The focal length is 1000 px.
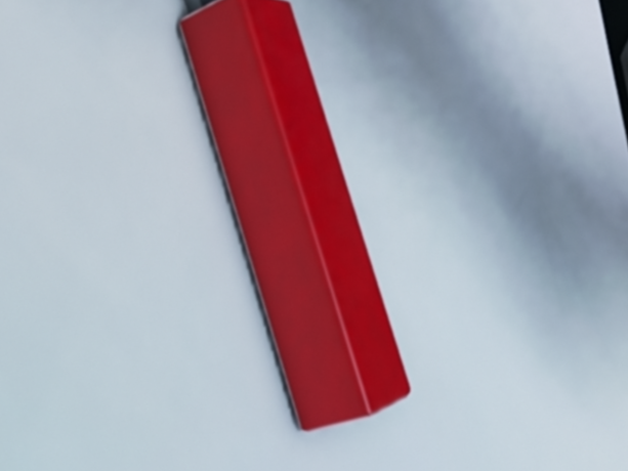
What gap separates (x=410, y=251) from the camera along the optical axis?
240mm

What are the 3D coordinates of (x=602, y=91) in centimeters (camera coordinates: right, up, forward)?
(13.2, 6.6, 45.0)

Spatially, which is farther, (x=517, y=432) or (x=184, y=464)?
(x=517, y=432)

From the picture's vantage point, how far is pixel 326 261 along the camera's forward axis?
0.174 meters

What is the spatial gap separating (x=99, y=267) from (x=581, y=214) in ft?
0.822

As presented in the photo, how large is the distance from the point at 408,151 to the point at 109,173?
113 mm

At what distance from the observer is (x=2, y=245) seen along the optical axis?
0.137m

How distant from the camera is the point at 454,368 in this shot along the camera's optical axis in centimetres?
24.0

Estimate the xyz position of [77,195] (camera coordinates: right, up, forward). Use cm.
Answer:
(-3.6, 0.6, 15.2)

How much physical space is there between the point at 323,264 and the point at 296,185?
1.5cm

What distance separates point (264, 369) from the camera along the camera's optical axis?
0.584ft

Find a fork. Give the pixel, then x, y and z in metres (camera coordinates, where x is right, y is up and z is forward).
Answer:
[278,184], at (-0.006, 0.009, 0.177)

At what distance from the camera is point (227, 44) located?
0.180 metres

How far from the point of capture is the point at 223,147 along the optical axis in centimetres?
18.2

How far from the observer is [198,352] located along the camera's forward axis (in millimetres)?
164

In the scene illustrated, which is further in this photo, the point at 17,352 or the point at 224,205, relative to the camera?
the point at 224,205

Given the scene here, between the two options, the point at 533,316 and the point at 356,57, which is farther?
the point at 533,316

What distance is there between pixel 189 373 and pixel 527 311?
15.3cm
